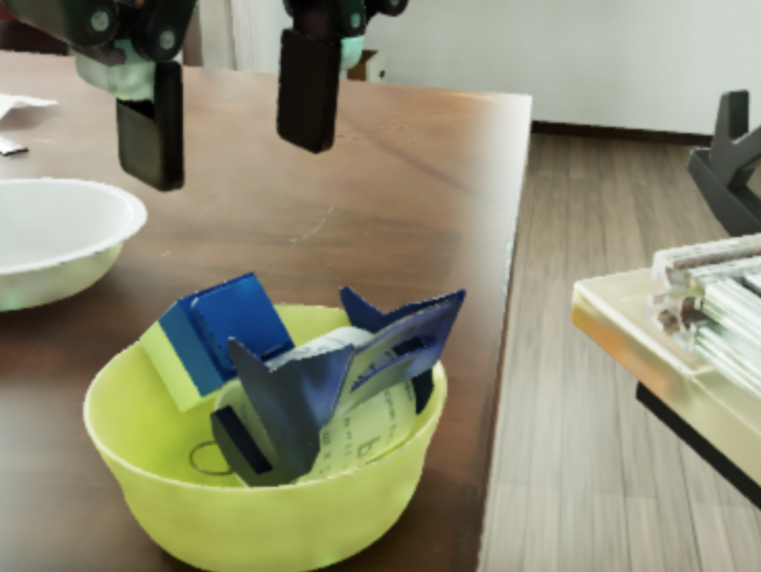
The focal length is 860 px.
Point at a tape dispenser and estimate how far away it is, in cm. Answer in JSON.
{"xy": [344, 394], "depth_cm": 26.4}
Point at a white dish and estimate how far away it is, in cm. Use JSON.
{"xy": [15, 225], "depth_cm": 49.5}
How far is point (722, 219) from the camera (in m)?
0.504
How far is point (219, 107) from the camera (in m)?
0.814
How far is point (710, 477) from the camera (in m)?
1.589
